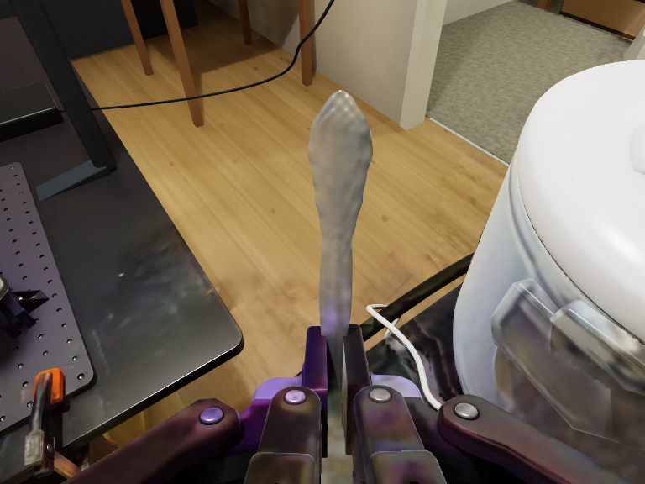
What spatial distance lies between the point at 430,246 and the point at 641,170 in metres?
1.555

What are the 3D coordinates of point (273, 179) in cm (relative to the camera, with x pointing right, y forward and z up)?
(-23.4, 201.9, 29.8)

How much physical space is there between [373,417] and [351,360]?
0.028 meters

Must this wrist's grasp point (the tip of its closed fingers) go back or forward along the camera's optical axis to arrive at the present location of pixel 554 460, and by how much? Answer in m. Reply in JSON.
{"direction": "back", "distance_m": 0.066}

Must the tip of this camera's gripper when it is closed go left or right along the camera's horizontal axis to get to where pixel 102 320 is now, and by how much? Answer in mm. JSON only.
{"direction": "left", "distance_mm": 269}

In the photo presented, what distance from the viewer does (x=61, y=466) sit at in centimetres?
40.7

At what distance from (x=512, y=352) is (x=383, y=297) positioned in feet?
4.341

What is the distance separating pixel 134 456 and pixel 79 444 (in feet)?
1.441

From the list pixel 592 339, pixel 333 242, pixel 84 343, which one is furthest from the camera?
pixel 84 343

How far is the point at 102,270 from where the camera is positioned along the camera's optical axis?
56.0 centimetres

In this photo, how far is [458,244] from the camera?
1734mm

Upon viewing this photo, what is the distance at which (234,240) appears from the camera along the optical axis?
5.778ft

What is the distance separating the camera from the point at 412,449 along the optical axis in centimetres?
8.2

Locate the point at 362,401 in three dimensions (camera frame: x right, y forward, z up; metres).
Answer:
(0.009, 0.097, -0.036)

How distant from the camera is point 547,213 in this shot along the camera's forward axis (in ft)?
0.712

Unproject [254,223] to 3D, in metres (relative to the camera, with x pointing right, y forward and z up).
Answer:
(-0.291, 1.824, 0.078)

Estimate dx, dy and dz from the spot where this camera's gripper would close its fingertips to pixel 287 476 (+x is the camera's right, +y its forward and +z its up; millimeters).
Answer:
(-10, -74, -2)

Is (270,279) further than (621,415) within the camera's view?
Yes

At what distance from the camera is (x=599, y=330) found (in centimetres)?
19.3

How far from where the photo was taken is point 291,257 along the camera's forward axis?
1697 mm

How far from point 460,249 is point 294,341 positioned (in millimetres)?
771

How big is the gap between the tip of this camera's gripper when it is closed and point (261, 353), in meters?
1.337

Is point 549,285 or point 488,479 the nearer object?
point 488,479

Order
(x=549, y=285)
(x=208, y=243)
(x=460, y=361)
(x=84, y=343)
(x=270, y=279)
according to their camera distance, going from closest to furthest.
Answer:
(x=549, y=285) < (x=460, y=361) < (x=84, y=343) < (x=270, y=279) < (x=208, y=243)

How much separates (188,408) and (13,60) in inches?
46.42

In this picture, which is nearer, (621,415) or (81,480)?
(81,480)

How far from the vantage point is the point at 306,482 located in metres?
0.070
